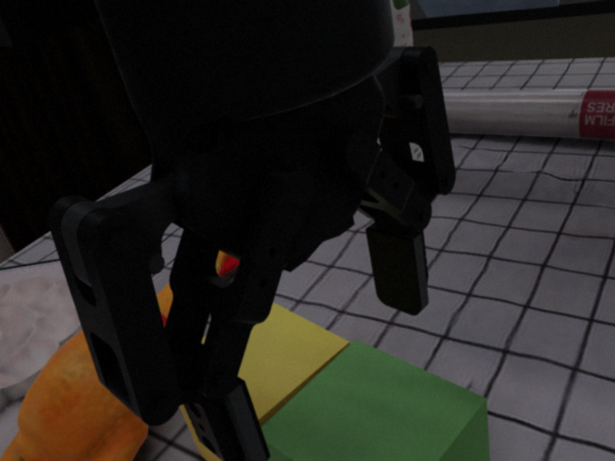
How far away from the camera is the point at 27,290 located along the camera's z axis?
1.689ft

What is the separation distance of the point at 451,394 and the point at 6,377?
33.0 centimetres

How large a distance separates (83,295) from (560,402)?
0.27 metres

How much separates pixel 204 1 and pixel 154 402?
0.320ft

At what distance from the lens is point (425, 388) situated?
24.9 centimetres

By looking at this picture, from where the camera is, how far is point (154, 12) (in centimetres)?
12.0

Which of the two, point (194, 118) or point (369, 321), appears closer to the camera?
point (194, 118)

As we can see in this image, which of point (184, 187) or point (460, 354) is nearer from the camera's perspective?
point (184, 187)

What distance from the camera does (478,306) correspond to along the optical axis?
0.40m

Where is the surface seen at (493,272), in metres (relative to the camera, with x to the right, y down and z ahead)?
(0.138, 0.031, 0.426)

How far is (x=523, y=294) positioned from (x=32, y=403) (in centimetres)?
32.0

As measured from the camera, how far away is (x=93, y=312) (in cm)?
13.8

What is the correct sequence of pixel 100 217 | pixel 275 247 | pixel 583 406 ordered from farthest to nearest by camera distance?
1. pixel 583 406
2. pixel 275 247
3. pixel 100 217

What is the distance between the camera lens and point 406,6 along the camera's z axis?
0.49 metres

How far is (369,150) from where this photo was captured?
0.17 meters

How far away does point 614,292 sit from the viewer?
15.00 inches

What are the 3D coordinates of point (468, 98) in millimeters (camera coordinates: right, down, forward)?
(176, -145, 627)

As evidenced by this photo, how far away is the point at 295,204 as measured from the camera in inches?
6.04

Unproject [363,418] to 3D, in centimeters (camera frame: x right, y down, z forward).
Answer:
(2.4, 8.0, 24.1)

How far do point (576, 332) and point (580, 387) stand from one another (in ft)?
0.15

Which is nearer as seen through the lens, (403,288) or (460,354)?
(403,288)

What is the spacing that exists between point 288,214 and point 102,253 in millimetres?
50

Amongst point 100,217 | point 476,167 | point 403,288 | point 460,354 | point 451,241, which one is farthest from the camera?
point 476,167
